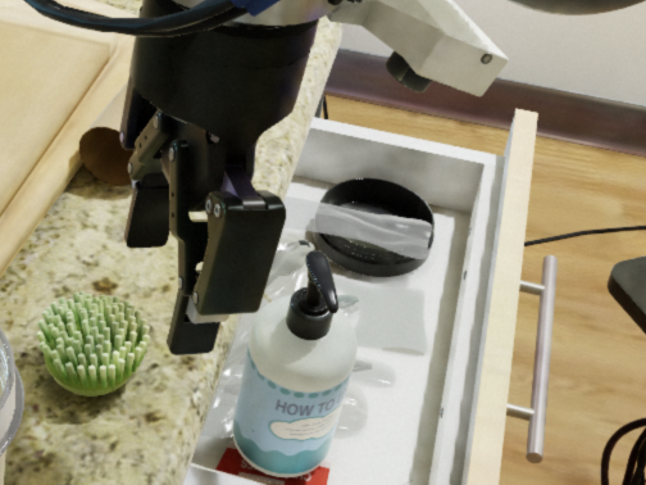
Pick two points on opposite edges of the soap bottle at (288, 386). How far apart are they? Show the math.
True size ≈ 6.5 cm
Edge pixels: (242, 375), (343, 400)
Apparent size = √((343 − 242)² + (400 − 375)²) = 104 px
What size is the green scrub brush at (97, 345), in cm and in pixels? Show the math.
True size ≈ 6.2 cm
Edge pixels: (37, 336), (144, 352)
Apparent size = √((144 − 37)² + (352 − 336)²) = 108 px
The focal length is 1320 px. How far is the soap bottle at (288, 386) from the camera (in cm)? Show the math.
Depth = focal length × true size / apparent size = 1320 × 6.5 / 104 = 82.5 cm
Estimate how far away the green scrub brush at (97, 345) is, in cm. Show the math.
Depth = focal length × true size / apparent size = 1320 × 6.2 / 108 = 75.8 cm
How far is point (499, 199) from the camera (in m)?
1.04
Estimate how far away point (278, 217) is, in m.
0.54
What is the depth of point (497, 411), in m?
0.82
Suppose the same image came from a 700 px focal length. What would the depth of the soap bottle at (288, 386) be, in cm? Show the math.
Depth = focal length × true size / apparent size = 700 × 6.5 / 104 = 43.8 cm
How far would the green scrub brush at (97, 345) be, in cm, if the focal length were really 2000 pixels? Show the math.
Depth = focal length × true size / apparent size = 2000 × 6.2 / 108 = 114.8 cm
